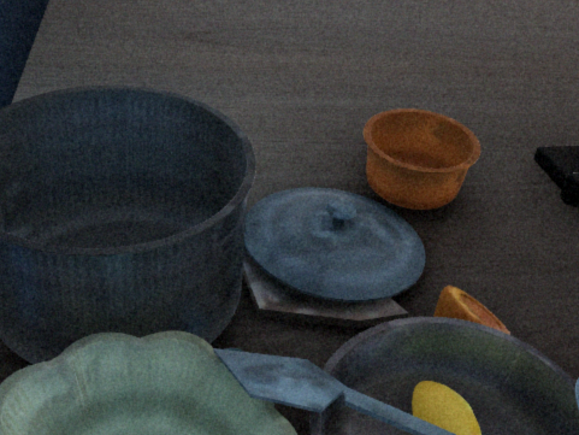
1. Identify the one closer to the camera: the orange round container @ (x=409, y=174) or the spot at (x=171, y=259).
The spot at (x=171, y=259), I think.
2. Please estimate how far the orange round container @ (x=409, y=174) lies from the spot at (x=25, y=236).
About 19.8 centimeters, straight-line.
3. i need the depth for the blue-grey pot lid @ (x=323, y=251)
The camera is 35.4 centimeters from the blue-grey pot lid @ (x=323, y=251).
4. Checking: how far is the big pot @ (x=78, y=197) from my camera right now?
Approximately 37.0 centimeters.
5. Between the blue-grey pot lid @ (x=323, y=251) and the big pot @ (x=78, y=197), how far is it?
Around 12.6 centimeters, point to point.
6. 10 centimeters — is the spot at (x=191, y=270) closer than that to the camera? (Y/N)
N
